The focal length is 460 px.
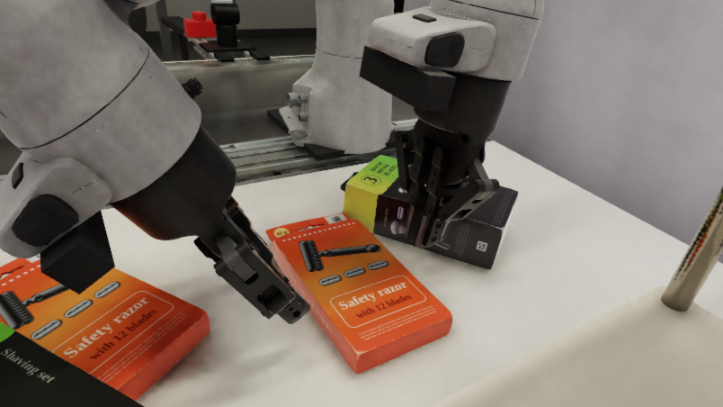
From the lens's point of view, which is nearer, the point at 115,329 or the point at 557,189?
the point at 115,329

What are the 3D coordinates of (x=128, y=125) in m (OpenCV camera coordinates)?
(-0.120, -0.040, 0.241)

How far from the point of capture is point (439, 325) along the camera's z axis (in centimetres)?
39.6

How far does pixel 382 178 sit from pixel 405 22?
0.750 ft

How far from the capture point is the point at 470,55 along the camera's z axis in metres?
0.344

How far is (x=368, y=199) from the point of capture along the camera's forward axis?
0.529 metres

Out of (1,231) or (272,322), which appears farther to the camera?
(272,322)

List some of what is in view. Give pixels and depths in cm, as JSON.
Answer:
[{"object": "orange razor box", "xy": [375, 284], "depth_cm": 42.9}]

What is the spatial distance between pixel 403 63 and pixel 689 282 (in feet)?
0.910

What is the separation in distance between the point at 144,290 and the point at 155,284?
4.6cm

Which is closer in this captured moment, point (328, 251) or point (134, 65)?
point (134, 65)

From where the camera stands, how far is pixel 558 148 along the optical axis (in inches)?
30.10

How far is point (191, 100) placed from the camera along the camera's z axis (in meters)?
0.284

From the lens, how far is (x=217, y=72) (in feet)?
3.449

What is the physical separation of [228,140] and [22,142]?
0.512 m

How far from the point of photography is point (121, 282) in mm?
405

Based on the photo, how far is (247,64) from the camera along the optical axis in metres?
1.130

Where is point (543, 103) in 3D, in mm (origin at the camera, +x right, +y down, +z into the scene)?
(303, -166, 775)
